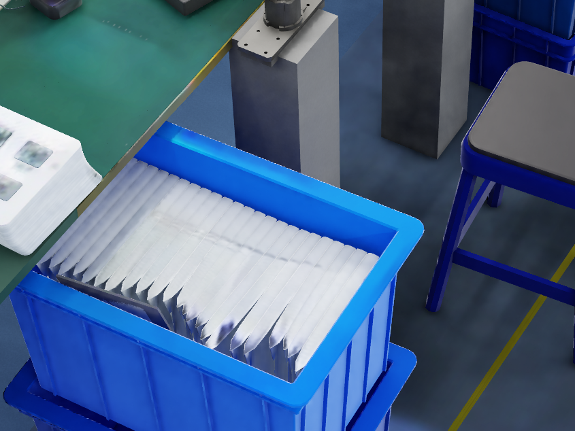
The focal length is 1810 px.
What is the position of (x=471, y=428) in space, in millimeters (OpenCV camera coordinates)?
(355, 410, 3479)

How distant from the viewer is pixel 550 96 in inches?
134.60

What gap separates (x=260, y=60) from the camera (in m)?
3.101

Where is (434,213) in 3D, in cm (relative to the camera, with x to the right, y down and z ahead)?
(31.3, -0.5, 385.4)

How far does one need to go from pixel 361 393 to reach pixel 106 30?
2.520ft

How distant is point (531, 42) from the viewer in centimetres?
389.9

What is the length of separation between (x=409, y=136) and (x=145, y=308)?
4.198ft

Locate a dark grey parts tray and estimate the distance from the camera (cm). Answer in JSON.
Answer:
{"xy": [183, 3], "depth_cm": 315.1}

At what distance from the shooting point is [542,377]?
3556 mm

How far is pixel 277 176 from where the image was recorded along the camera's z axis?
9.793 feet

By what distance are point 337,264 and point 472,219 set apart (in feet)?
2.499

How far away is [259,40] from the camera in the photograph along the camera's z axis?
310.1 centimetres

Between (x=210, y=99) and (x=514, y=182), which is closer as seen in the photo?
(x=514, y=182)

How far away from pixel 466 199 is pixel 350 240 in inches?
20.68

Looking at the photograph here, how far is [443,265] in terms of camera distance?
11.720 feet

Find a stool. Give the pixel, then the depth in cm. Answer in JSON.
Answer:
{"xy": [556, 140], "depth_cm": 334.2}

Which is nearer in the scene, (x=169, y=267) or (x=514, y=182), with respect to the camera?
(x=169, y=267)

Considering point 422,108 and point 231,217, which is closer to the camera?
point 231,217

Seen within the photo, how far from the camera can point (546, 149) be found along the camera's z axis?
10.914 feet
